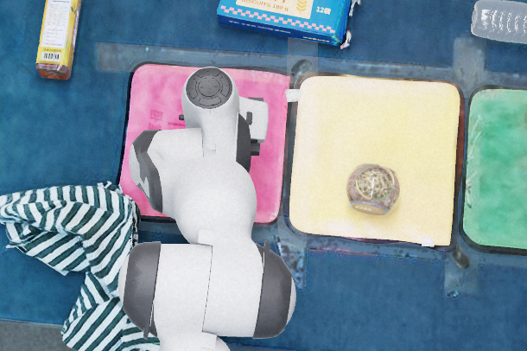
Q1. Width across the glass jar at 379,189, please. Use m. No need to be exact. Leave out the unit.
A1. 0.1

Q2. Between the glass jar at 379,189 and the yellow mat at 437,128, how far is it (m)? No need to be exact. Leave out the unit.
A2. 0.2

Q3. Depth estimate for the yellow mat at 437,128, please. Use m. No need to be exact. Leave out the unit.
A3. 2.3

